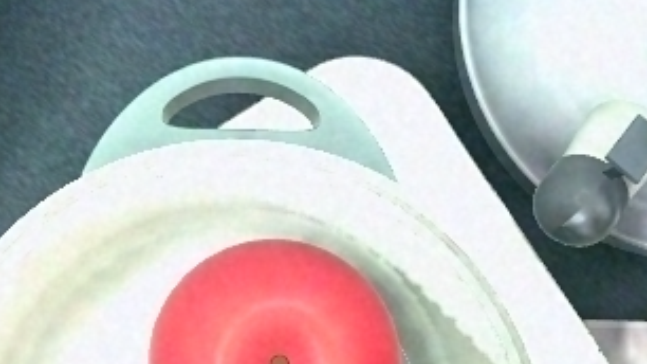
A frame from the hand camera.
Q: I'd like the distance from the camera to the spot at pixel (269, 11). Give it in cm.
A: 30.5 centimetres
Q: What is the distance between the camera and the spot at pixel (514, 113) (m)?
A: 0.281 metres
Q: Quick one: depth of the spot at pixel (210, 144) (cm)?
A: 20.5 centimetres
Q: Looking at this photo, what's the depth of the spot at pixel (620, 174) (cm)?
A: 23.3 centimetres
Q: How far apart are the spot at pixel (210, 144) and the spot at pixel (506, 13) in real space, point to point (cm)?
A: 9.8 centimetres
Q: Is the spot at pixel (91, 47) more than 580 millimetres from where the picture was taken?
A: No
